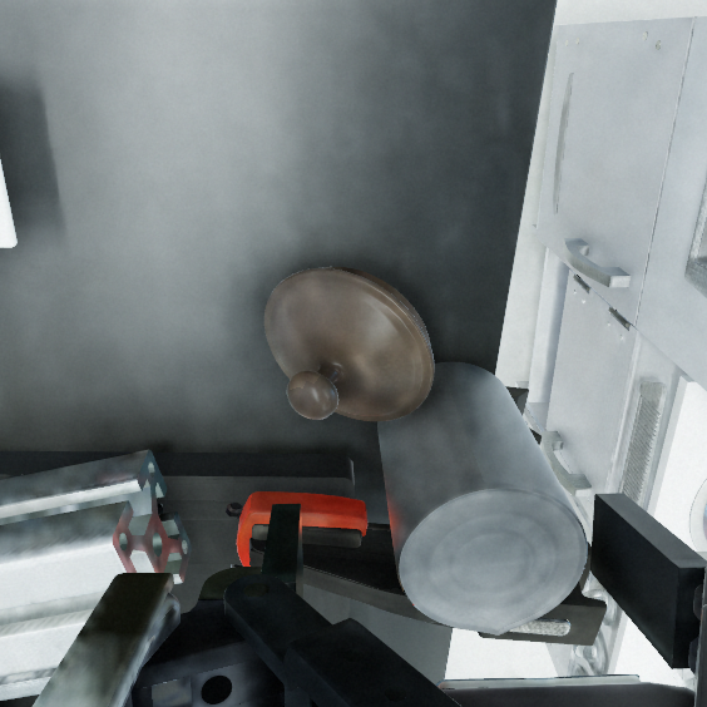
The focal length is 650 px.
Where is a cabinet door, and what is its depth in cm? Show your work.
Pixel: (597, 366)
Edge pixels: (572, 494), (605, 299)
Span in the image = √((605 − 572)² + (494 − 299)²) = 198 px
Real span ≈ 21.6 cm
Distance = focal length × real span ÷ span in the image = 650 × 21.6 ÷ 198 = 70.9 cm
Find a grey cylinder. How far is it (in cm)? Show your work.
Pixel: (487, 527)
Edge pixels: (412, 412), (528, 622)
Span in the image = √((528 − 412)² + (622 − 412)²) = 240 px
Real span ≈ 5.8 cm
Distance = focal length × real span ÷ span in the image = 650 × 5.8 ÷ 240 = 15.7 cm
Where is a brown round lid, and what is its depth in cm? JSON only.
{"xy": [342, 311], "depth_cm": 15.8}
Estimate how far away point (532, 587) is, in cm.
15.1
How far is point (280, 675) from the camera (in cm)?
9.8
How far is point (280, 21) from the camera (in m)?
0.153
